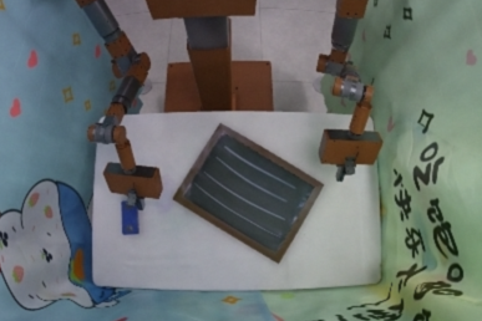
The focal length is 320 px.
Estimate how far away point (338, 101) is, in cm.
145.1
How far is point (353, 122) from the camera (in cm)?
73.0
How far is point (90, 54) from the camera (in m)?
0.98
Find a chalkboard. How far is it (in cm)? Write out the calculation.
Position in the image: (242, 199)
Edges: (195, 160), (302, 224)
Size in the image = √((302 − 195)² + (224 − 160)²) = 125 px
Physical size ≈ 40.4 cm
Depth = focal length × physical size ÷ size in the image = 320 × 40.4 ÷ 125 = 103.4 cm
